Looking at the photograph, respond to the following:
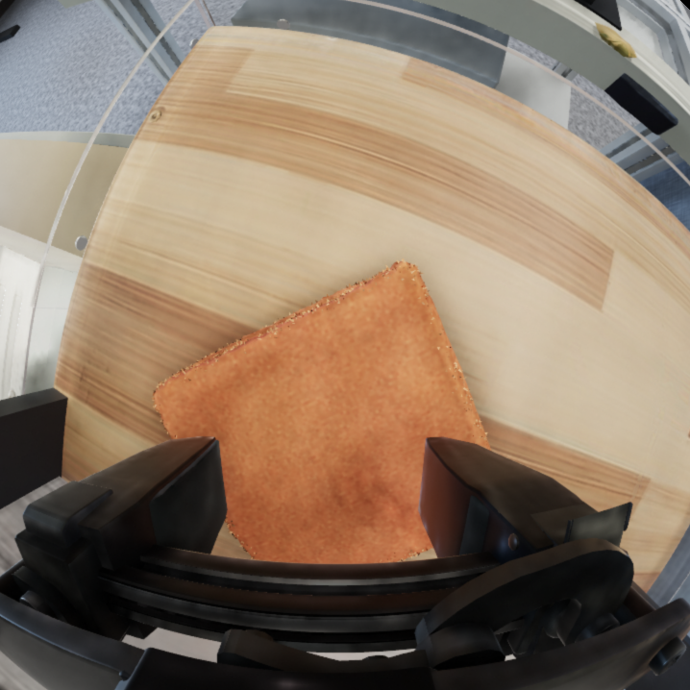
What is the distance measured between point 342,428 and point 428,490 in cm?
4.0

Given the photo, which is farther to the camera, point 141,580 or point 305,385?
point 305,385

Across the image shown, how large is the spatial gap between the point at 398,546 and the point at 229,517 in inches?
2.47

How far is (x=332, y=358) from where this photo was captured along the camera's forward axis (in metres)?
0.10

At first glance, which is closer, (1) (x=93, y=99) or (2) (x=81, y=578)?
(2) (x=81, y=578)

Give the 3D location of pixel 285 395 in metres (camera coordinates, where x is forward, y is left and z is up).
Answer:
(0.106, 0.019, -0.016)

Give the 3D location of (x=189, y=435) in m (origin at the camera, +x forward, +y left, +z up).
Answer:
(0.101, 0.051, -0.030)

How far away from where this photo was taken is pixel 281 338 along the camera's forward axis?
0.10 metres

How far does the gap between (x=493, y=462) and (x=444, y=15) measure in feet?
1.66

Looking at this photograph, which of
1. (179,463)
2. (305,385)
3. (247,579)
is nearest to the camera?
(247,579)

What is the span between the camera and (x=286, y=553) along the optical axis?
10.7 centimetres

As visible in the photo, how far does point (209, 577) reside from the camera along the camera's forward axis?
0.04 meters

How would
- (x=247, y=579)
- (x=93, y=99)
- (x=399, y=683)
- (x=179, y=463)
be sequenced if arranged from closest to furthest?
(x=399, y=683) < (x=247, y=579) < (x=179, y=463) < (x=93, y=99)

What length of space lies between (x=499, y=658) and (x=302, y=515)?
0.10 meters

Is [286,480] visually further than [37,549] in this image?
Yes

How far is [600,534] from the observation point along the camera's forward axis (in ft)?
0.10

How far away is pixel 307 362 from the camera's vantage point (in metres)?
0.10

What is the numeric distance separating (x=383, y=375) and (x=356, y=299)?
0.03 meters

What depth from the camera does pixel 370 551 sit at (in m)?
0.11

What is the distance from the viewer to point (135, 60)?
0.61m

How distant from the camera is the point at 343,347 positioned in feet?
0.34

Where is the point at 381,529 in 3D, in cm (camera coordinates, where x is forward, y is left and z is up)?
(10.8, -1.3, -6.6)

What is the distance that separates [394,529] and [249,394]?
0.230 ft
